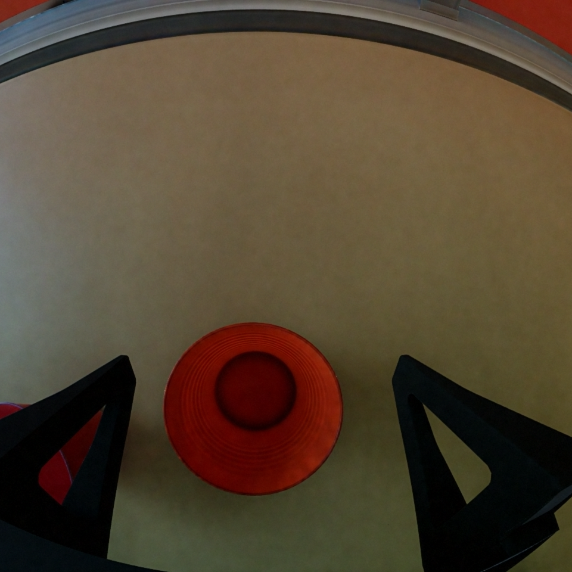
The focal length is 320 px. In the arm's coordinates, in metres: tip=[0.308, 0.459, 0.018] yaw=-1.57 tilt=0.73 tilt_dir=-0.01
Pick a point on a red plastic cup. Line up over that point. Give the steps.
Red plastic cup: at (238, 430)
Going straight down, the gripper lands at: (262, 364)
Gap right in the image: about -0.016 m
Gap up in the image: about -0.044 m
Image right, in the arm's axes = (cos(yaw), sin(yaw)) = (cos(-1.57), sin(-1.57)) = (0.001, -1.000)
Image up, in the arm's axes = (-sin(yaw), cos(yaw)) = (1.000, 0.001)
Move = gap right * image right + gap up * image up = -0.016 * (0.001, -1.000) + (-0.044) * (1.000, 0.001) = (-0.044, 0.016) m
Goal = tip + move = (0.308, 0.459) + (-0.044, 0.016) = (0.264, 0.475) m
Distance to move = sqrt((-0.044)^2 + 0.016^2) = 0.047 m
Lined up before moving (within 0.02 m)? 0.047 >= 0.02, so no
